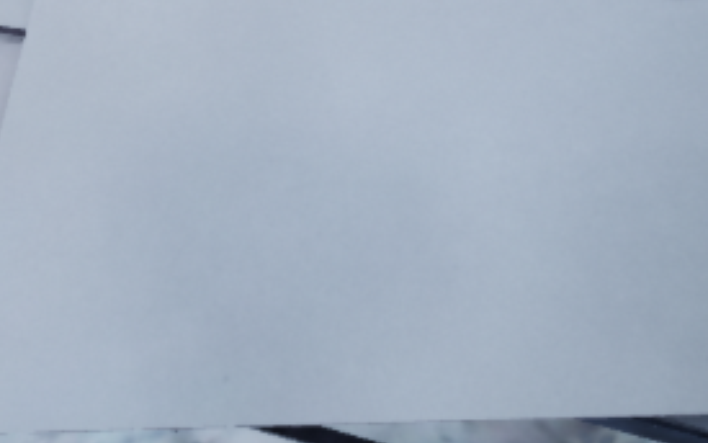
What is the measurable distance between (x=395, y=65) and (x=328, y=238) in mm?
110

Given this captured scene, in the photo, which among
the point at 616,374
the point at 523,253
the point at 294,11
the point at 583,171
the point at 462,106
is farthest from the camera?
the point at 294,11

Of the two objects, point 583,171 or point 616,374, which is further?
point 583,171

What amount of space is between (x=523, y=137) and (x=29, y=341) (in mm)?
255

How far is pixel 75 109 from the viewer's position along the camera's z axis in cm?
35.2

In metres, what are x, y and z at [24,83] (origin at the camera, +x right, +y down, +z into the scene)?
(-0.176, -0.073, 0.361)

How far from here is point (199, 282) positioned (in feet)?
0.99

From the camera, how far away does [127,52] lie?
1.213 ft

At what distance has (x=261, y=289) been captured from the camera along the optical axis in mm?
300

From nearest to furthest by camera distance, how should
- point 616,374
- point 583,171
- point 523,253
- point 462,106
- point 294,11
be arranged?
point 616,374 < point 523,253 < point 583,171 < point 462,106 < point 294,11

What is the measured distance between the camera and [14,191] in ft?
1.08

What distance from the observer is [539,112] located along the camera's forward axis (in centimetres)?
34.4

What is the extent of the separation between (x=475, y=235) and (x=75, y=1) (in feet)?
0.87

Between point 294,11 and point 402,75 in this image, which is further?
point 294,11

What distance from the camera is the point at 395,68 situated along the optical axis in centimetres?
36.0

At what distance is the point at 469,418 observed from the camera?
0.27 metres

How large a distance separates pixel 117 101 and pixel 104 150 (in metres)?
0.03

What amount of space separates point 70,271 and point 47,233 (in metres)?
0.03

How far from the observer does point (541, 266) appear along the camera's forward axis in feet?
0.99

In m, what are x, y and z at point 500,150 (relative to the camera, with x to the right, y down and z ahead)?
(0.075, -0.036, 0.333)

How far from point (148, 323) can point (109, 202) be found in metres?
0.07

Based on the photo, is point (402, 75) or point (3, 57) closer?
point (402, 75)

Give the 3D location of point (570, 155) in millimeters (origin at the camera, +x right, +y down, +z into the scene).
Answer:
(110, -33, 331)
